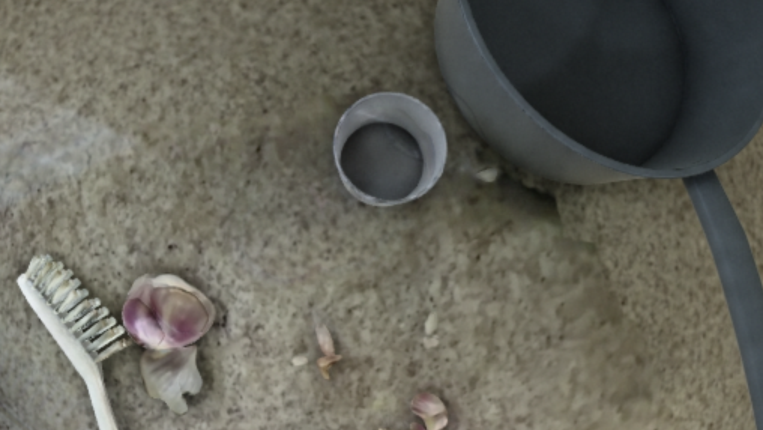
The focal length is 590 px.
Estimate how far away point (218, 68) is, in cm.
30.2
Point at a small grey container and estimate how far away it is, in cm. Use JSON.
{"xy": [376, 160], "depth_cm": 30.2}
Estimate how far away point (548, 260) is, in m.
0.30
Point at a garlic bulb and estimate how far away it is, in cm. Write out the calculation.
Pixel: (173, 304)
Opposite edges: (152, 398), (176, 275)
Span in pixels = √((176 − 152)² + (398 − 275)²) = 125 px
Real span ≈ 6.6 cm
Distance from the camera = focal length × real span ÷ span in pixels = 590 × 6.6 ÷ 125 = 31.2 cm
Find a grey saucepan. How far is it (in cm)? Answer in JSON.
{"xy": [613, 78], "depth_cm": 29.7}
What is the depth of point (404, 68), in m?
0.30
